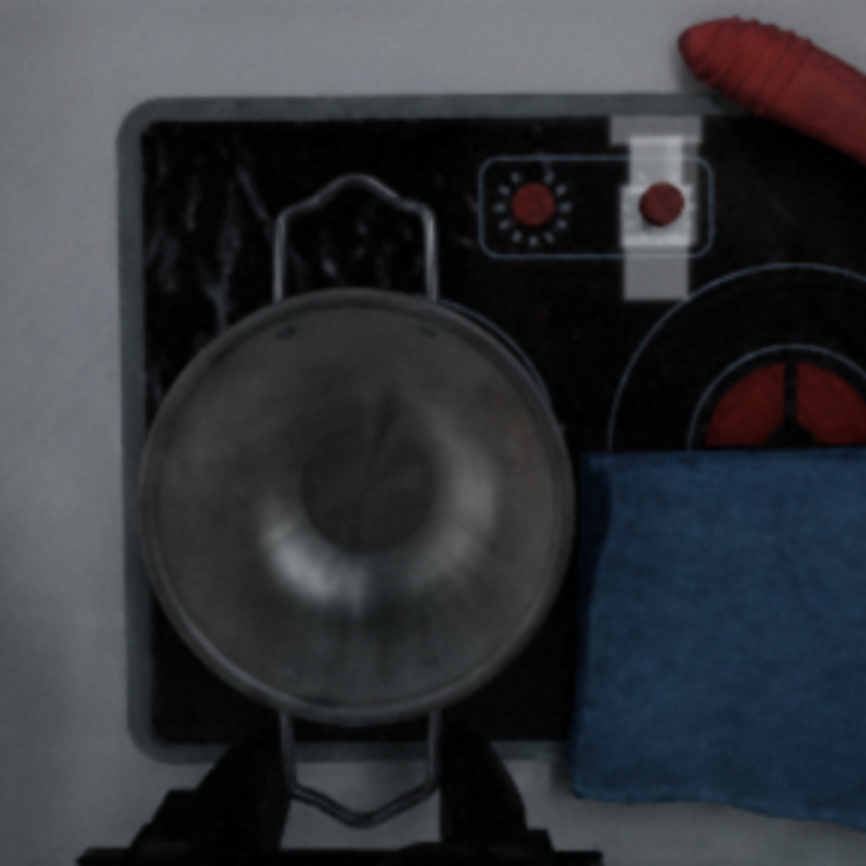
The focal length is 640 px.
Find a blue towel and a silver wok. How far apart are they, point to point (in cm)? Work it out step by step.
Blue towel: at (776, 628), depth ≈ 18.0 cm
Silver wok: at (340, 501), depth ≈ 17.2 cm
Gap across the image ≈ 12.7 cm
Depth gap = 18.0 - 17.2 = 0.8 cm
Distance = √(gap across the image² + depth gap²) = √(12.7² + 0.8²) = 12.7 cm
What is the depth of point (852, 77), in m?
0.17
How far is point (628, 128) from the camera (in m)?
0.18
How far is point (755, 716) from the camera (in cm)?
18.1
